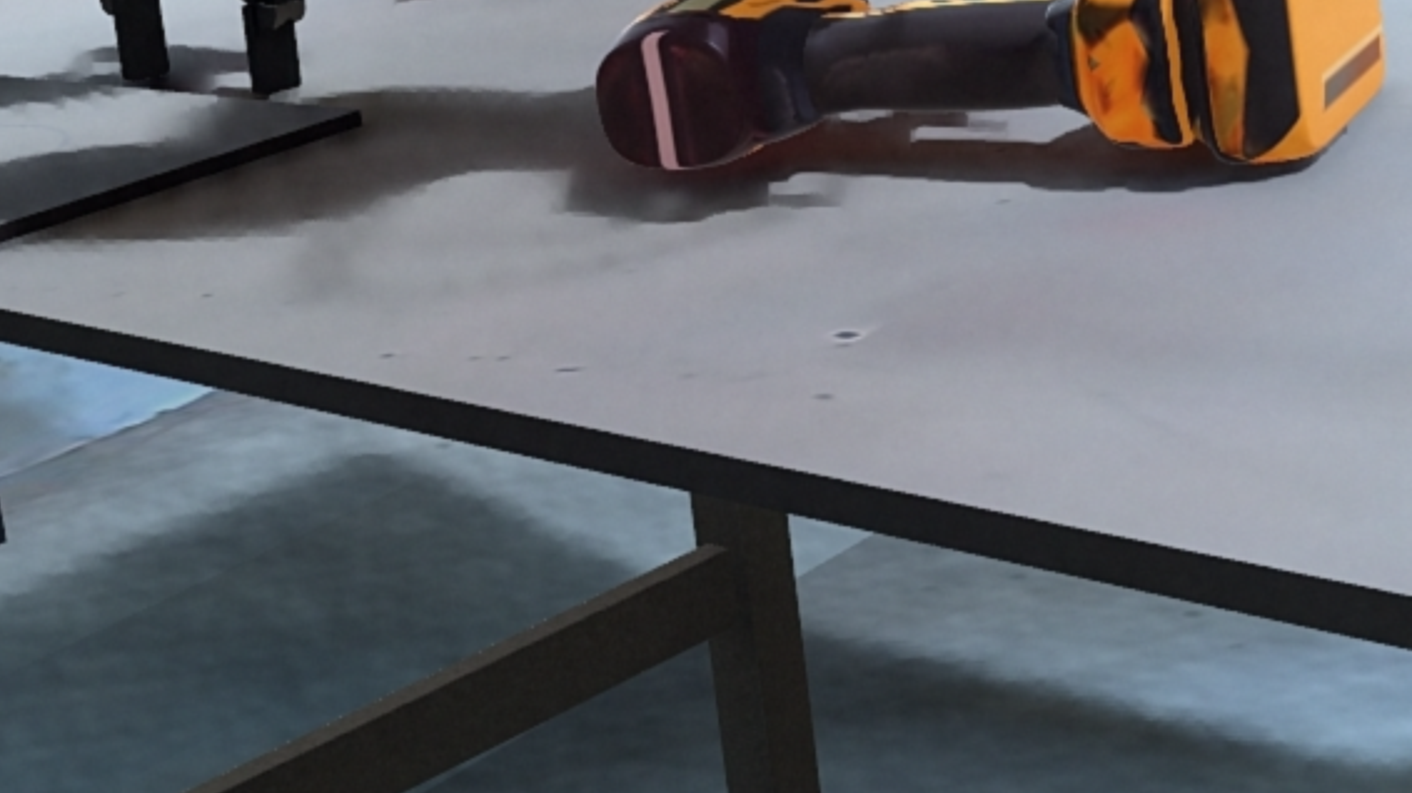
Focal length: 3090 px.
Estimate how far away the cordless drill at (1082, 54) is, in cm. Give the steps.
Physical size: about 25.3 cm
Opposite edges: (606, 135), (1379, 4)
Apparent size = sqrt((1379 - 606)^2 + (135 - 4)^2) = 784 px
Depth = focal length * physical size / apparent size = 3090 * 25.3 / 784 = 99.7 cm
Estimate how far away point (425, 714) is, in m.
2.050
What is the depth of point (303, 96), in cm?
127.0
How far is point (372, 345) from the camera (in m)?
0.899
